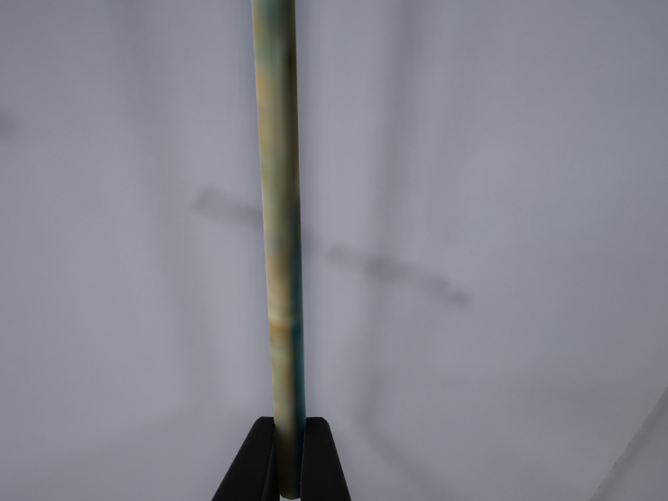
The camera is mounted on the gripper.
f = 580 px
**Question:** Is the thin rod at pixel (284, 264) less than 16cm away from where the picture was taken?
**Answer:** yep

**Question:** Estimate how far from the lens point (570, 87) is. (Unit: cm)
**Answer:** 9.7

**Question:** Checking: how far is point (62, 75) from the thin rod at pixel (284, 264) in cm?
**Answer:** 5.3

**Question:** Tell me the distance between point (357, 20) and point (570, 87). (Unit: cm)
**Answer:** 3.7

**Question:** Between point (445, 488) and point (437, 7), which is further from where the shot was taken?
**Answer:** point (445, 488)

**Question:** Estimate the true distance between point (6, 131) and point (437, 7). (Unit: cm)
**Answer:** 7.5

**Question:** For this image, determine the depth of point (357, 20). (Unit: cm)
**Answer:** 9.4

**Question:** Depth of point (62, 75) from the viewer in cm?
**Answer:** 9.7

